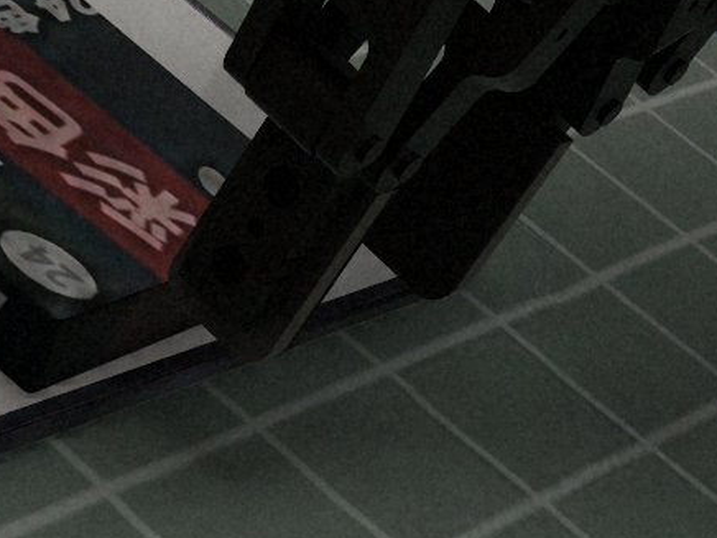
Q1. Give me the depth of pixel (x=33, y=321). Answer in cm.
A1. 56.3 cm

Q2. does pixel (x=115, y=166) sit further than 33 cm away from the lens
A2. yep

Q3. Tell me if pixel (x=599, y=48) is nearer to the camera than 30 cm.
A3. nope

Q4. From where this photo was taken, how far away is pixel (x=17, y=137) in cm?
A4. 60.4 cm

